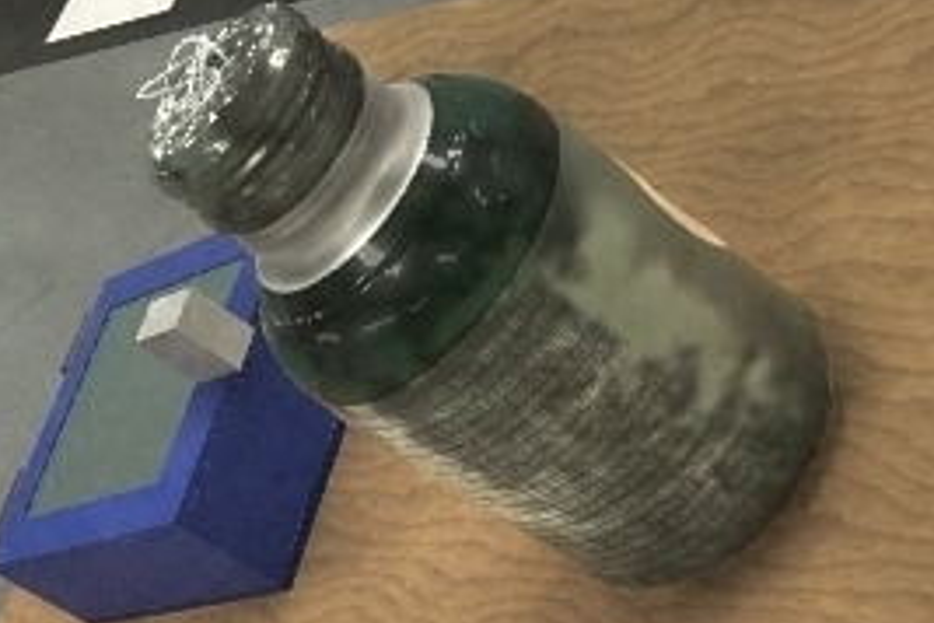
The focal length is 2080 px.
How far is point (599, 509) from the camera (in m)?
0.37
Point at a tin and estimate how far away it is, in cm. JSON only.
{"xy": [218, 432], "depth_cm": 50.6}
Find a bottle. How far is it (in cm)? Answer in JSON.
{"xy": [453, 362], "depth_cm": 34.8}
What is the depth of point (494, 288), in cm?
34.4
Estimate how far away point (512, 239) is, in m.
0.34
